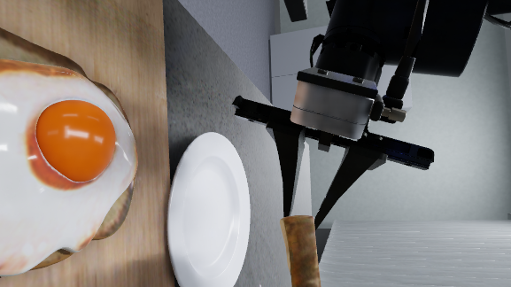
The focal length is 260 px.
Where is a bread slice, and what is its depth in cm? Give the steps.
Location: (305, 254)
Edges: (291, 280), (319, 277)
Apparent size = √((319 - 291)² + (280 - 277)²) = 28 px
Actual size ≈ 1.5 cm
Distance from the camera = focal length × actual size / apparent size = 260 × 1.5 / 28 = 13.9 cm
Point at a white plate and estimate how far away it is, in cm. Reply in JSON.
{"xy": [222, 236], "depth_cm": 36.0}
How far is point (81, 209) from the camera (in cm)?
13.3
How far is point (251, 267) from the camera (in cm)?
47.4
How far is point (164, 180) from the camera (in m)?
0.231
